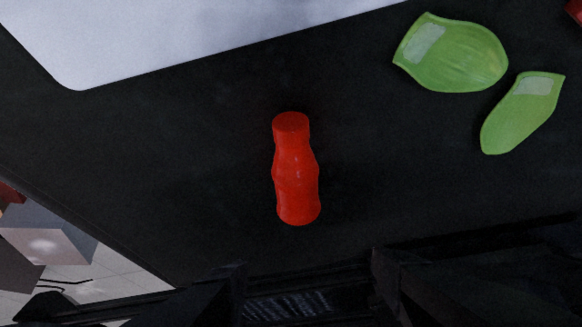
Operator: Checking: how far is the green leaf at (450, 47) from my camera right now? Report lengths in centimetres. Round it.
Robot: The camera is 16 centimetres from the green leaf at (450, 47).
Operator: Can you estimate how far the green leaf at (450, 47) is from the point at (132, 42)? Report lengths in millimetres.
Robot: That's roughly 147 millimetres.
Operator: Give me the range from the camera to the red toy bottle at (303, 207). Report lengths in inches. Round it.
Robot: 8 inches or so.
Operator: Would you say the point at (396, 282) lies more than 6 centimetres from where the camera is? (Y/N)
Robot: Y
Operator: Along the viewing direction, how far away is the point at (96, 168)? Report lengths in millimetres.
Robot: Roughly 215 millimetres from the viewpoint.
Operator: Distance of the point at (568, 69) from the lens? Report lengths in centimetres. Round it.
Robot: Approximately 17 centimetres.
